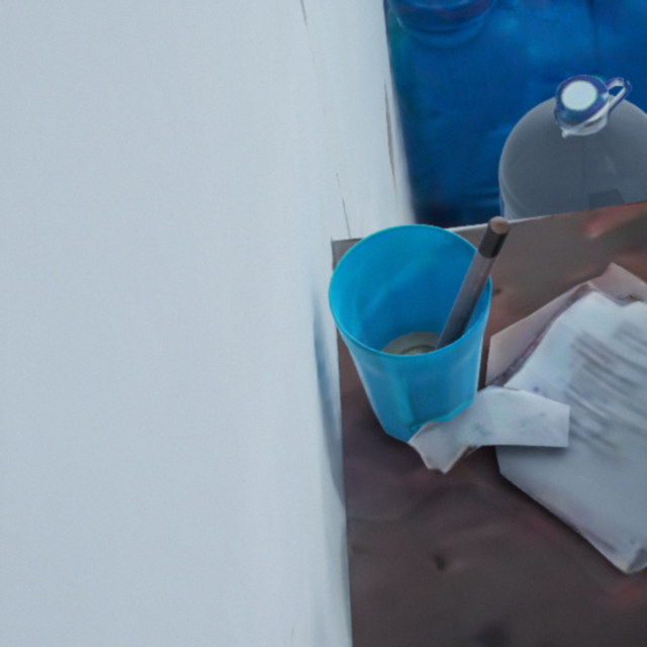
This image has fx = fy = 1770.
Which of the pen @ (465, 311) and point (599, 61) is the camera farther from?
Point (599, 61)

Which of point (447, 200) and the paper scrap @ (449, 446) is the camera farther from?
Point (447, 200)

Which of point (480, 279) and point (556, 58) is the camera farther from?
Point (556, 58)

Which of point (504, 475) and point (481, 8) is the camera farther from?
Point (481, 8)

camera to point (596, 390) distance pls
33.8 inches

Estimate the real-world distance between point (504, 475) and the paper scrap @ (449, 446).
1.2 inches

